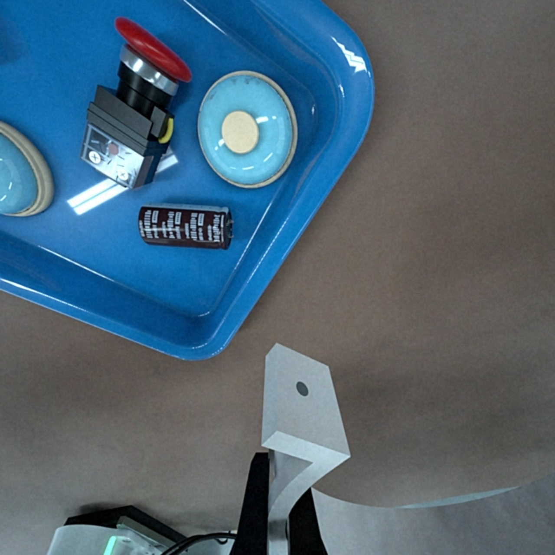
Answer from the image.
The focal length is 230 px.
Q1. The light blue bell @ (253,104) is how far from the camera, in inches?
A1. About 5.1 in.

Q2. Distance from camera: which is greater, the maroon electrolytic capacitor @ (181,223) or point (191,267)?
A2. Point (191,267) sits farther back.

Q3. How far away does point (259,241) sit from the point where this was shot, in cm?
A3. The depth is 18.7 cm.

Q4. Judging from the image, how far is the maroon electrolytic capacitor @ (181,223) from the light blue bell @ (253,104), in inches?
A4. Estimated: 3.4 in.

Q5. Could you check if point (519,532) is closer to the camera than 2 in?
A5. No

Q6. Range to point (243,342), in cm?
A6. Looks like 26.3 cm.

